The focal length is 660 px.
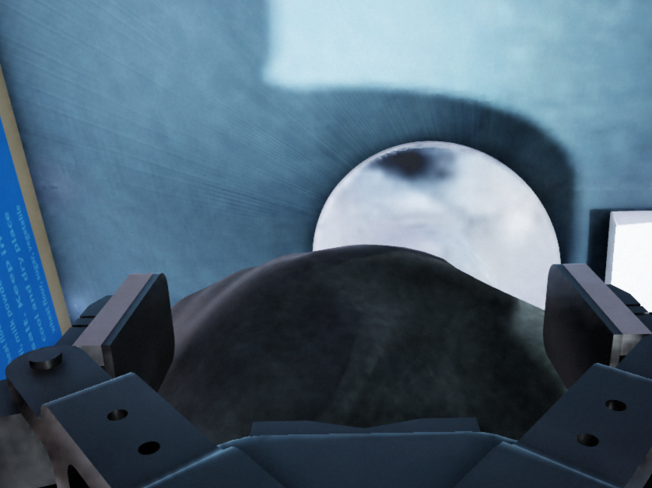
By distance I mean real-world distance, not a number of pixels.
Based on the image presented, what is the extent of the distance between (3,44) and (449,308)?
310mm

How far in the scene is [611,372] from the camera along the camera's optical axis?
0.288ft

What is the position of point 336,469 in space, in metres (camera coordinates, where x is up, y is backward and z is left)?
(-0.028, -0.080, -0.001)

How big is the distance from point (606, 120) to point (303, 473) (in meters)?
0.275

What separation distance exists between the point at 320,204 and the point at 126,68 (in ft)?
0.402

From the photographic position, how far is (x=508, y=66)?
306 mm

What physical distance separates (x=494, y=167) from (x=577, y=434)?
25.5 centimetres

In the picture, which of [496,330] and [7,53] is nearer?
[496,330]

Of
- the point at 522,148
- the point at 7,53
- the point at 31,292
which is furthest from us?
the point at 31,292

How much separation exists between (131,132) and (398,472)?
1.052 ft

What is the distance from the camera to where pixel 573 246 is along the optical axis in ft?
1.103

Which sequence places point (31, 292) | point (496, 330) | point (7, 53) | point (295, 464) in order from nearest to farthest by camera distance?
1. point (295, 464)
2. point (496, 330)
3. point (7, 53)
4. point (31, 292)

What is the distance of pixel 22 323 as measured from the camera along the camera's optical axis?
1.282ft

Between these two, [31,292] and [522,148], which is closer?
[522,148]

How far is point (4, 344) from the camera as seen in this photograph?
376 millimetres

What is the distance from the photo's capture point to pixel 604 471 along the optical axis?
0.069 metres

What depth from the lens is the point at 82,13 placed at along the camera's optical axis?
1.123ft

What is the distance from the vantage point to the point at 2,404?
105mm

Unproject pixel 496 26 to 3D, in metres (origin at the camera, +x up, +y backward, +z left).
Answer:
(0.098, -0.300, -0.076)

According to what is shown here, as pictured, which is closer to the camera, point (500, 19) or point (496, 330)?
point (496, 330)

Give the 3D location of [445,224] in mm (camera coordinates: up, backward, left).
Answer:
(9, -316, -57)

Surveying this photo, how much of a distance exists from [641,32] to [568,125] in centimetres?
4.9

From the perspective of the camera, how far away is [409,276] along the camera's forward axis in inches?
6.26
